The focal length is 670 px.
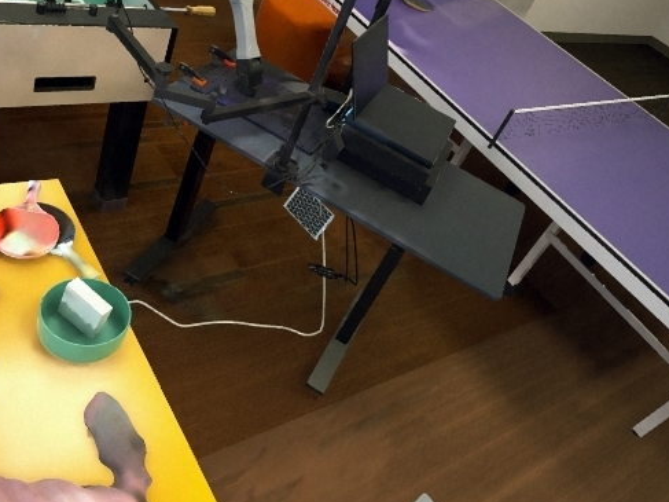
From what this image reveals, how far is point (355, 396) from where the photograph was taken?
8.185 feet

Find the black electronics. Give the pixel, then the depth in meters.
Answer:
(426, 134), 2.121 meters

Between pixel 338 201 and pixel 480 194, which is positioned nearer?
pixel 338 201

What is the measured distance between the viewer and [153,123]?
3246 mm

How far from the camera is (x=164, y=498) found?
3.809ft

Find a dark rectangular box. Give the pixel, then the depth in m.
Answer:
(383, 158), 2.017 m

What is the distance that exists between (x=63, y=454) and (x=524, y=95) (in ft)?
9.013

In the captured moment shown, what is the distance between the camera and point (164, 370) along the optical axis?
7.401 feet

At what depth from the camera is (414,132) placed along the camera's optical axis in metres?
2.095

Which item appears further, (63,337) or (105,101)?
(105,101)

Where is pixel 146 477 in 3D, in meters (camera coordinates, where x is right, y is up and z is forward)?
(-0.330, -0.397, 1.167)

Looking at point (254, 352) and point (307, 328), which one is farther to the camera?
point (307, 328)

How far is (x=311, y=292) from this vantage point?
9.204 ft

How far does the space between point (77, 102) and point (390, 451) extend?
1.619 meters

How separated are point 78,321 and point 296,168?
34.63 inches

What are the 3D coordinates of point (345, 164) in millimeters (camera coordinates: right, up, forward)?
(35, 277, 2129)

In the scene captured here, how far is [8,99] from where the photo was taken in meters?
2.041

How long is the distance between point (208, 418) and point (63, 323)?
96.5 centimetres

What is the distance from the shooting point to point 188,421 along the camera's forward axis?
215.6 centimetres
